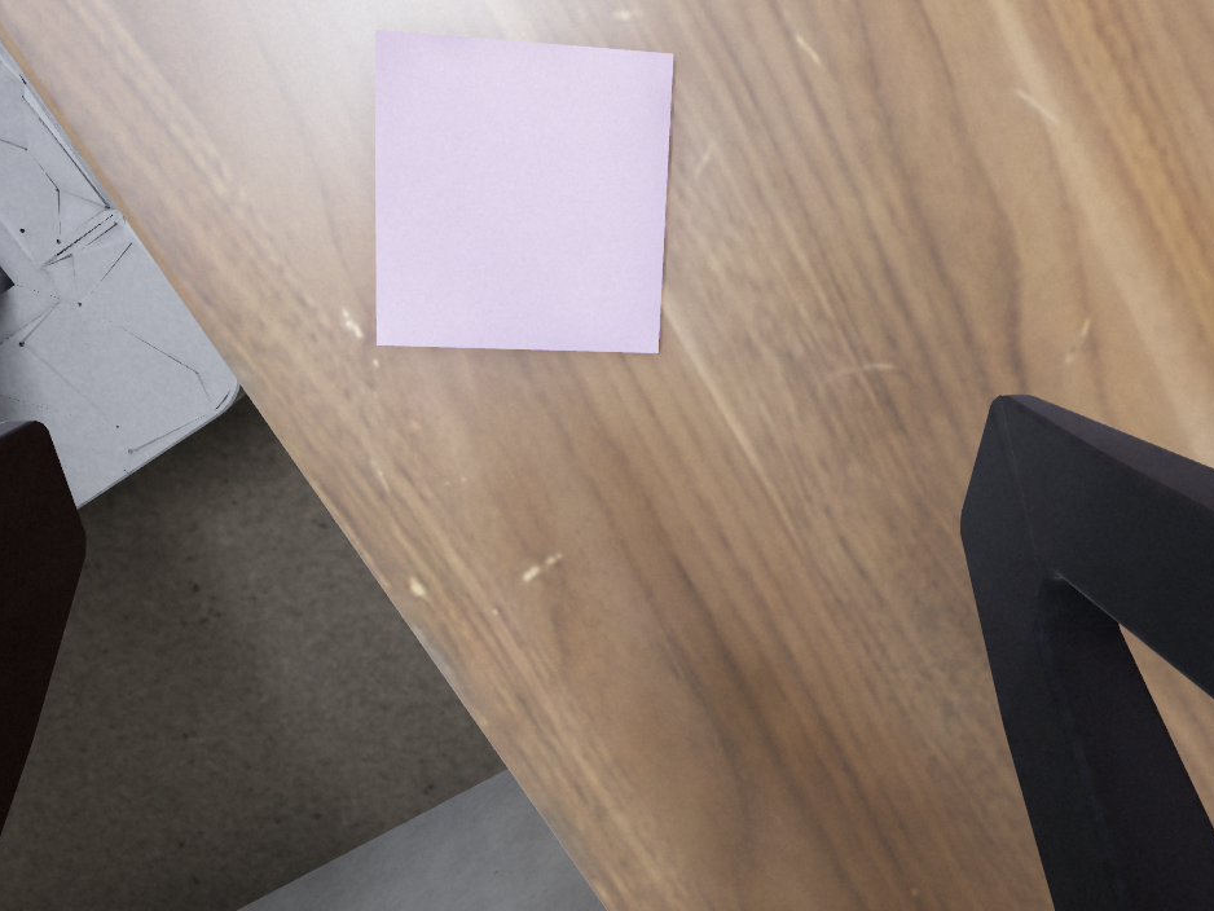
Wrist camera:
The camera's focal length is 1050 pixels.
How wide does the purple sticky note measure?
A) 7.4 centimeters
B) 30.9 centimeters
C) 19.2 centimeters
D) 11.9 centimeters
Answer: A)
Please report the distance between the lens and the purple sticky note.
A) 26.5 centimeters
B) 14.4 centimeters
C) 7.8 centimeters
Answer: A)
